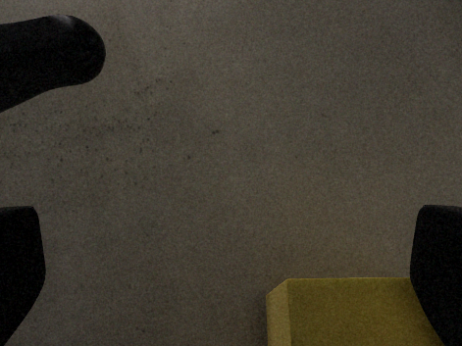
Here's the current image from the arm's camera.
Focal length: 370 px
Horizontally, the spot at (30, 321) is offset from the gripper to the left.
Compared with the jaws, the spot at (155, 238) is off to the left.
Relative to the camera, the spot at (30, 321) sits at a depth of 144 mm.
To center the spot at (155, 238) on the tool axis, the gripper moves 33 mm left and 32 mm down.
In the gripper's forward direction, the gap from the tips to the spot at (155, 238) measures 63 mm.
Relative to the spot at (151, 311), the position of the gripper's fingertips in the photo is higher.
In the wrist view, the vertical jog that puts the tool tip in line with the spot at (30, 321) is 57 mm down.
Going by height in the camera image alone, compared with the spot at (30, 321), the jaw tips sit higher.
